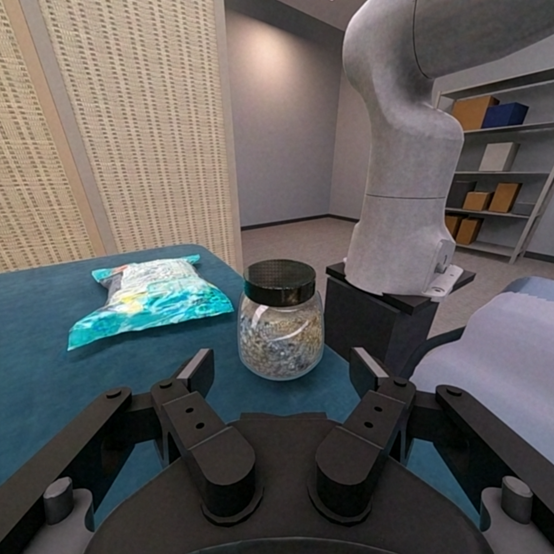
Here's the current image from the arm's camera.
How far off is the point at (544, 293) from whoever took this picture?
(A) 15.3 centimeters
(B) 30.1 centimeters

(B)

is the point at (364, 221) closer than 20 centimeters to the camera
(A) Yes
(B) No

(B)

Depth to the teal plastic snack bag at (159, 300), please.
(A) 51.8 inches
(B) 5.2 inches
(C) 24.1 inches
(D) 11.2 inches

(D)

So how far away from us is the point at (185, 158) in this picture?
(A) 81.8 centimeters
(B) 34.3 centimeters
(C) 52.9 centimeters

(A)

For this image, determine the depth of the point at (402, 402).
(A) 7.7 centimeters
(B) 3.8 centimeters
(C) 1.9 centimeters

(A)

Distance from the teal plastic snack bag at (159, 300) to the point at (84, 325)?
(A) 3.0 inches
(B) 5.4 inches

(A)

